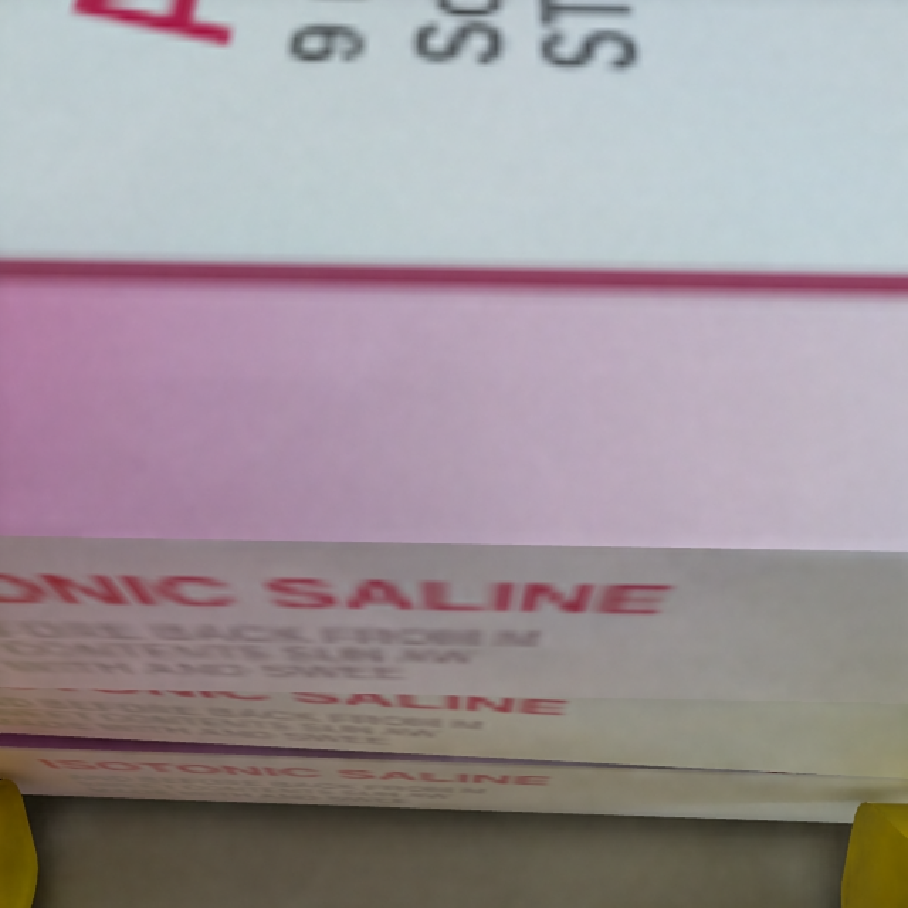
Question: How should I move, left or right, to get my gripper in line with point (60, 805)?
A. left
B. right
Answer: A. left

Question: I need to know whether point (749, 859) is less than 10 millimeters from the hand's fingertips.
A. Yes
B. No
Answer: B. No

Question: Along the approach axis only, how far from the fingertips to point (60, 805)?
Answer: 0.6 centimeters.

